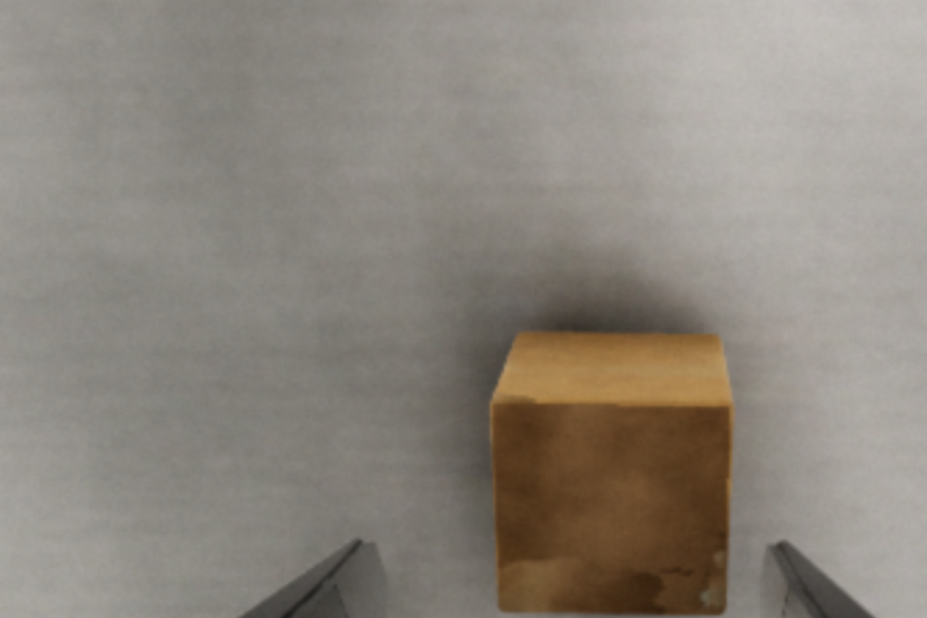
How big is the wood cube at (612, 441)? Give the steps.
True size ≈ 3.8 cm
Edge pixels: (612, 334), (612, 614)
Size in pixels = 614 - 334 = 280 px
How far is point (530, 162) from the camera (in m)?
0.154
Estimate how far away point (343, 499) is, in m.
0.172
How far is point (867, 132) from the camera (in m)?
0.152
